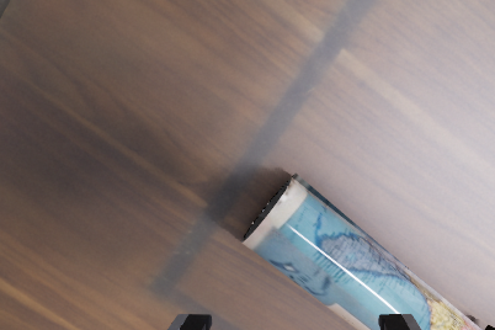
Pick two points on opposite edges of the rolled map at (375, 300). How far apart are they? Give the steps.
Physical size ≈ 6.7 cm
Endpoints: (354, 328), (404, 264)
Size in pixels = sqrt((404 - 354)^2 + (328 - 264)^2) = 81 px
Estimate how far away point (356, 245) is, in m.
0.277
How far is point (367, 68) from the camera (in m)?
0.300
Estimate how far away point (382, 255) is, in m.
0.291
